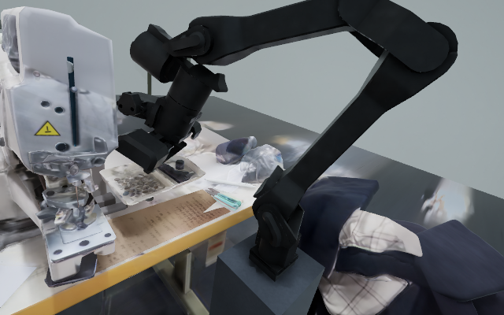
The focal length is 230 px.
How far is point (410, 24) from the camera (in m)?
0.221
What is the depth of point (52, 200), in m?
0.265
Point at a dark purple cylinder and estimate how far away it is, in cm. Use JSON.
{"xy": [229, 150], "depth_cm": 72.5}
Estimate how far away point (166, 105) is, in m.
0.357
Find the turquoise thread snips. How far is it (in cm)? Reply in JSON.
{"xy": [216, 193], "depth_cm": 58.4}
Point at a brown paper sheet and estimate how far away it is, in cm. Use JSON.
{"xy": [146, 234], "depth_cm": 42.6}
